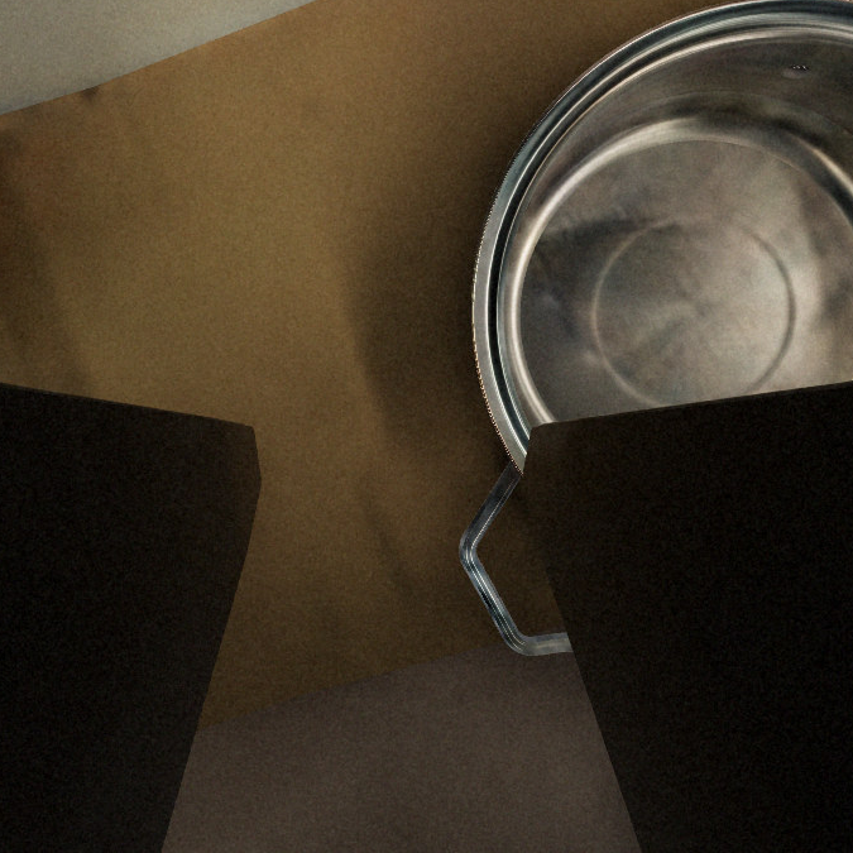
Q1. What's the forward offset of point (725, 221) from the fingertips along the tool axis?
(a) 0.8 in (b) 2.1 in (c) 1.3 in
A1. b

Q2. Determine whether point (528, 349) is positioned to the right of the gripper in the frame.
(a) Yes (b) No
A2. a

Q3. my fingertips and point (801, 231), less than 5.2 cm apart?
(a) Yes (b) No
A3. b

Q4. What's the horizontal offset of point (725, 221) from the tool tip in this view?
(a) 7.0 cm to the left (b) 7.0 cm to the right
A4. b

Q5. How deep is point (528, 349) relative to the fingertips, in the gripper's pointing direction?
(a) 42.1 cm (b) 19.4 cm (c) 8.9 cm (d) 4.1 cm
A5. d

